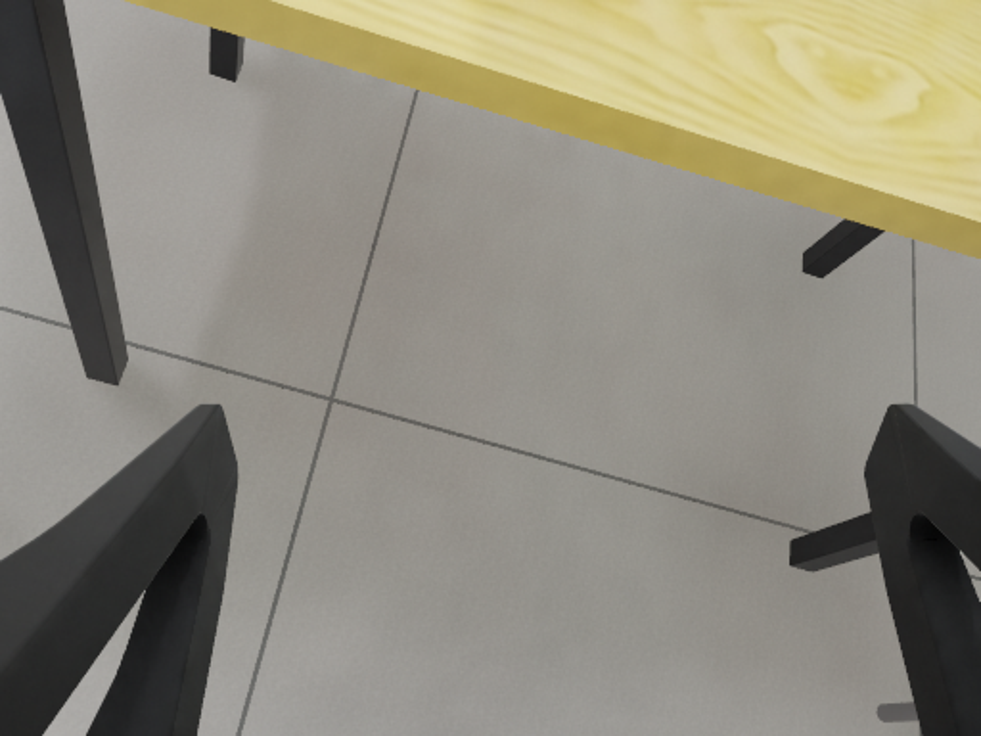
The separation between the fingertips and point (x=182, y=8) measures 31.1 cm.
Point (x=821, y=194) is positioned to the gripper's right.
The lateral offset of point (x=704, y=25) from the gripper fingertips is 8.8 cm right.
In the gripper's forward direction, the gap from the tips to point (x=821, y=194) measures 27.6 cm.
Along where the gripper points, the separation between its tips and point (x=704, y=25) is 32.8 cm.
